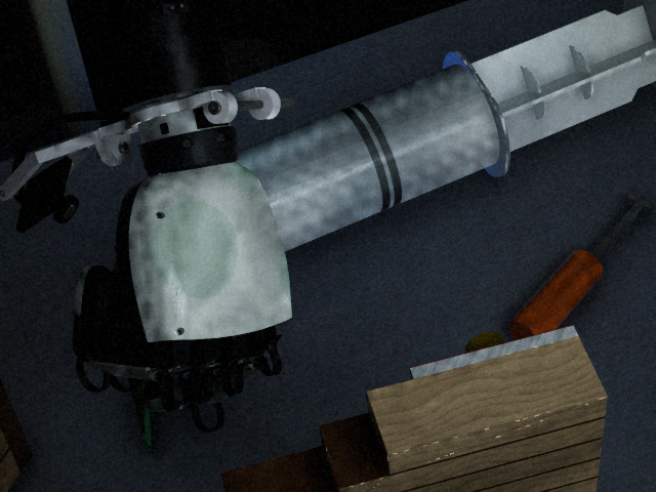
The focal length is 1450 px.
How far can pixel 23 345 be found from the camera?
873mm

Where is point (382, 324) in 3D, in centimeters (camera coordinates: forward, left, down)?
(86.3, -3.3, 4.7)

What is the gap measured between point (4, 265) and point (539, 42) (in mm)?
367

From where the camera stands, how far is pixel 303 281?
2.917 ft

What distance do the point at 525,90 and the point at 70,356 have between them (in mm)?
329

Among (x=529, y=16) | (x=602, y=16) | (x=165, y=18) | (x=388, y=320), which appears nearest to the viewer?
(x=165, y=18)

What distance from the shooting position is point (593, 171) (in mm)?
930

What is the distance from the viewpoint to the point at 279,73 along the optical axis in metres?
1.01

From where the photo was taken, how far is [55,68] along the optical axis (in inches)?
49.03

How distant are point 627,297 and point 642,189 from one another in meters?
0.09

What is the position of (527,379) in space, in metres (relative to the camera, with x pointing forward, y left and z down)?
(0.616, -0.085, 0.057)

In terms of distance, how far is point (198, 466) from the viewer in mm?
808

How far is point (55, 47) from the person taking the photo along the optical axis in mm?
1228

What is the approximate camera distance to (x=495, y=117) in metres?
0.88

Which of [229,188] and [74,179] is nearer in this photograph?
[229,188]

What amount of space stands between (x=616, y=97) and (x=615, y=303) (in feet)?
0.51

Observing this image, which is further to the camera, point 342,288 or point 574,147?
point 574,147
